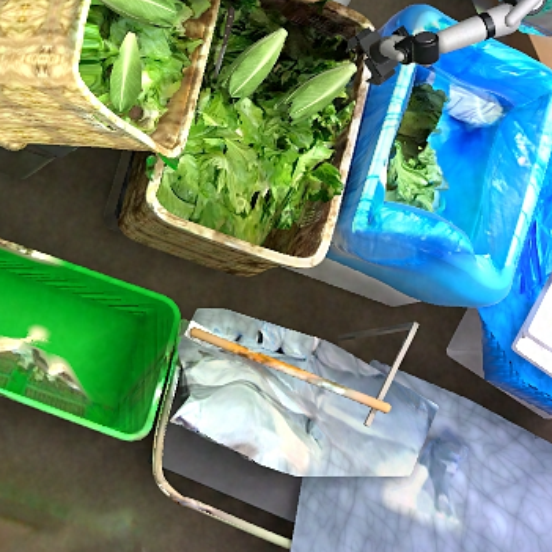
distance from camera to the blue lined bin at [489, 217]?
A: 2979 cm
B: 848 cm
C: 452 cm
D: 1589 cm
C

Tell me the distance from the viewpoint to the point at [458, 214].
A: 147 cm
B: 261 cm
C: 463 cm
C

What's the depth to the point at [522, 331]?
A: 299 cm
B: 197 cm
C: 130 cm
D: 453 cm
D

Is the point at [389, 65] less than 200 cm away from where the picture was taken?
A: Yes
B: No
B

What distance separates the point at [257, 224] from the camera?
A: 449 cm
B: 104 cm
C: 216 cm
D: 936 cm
A

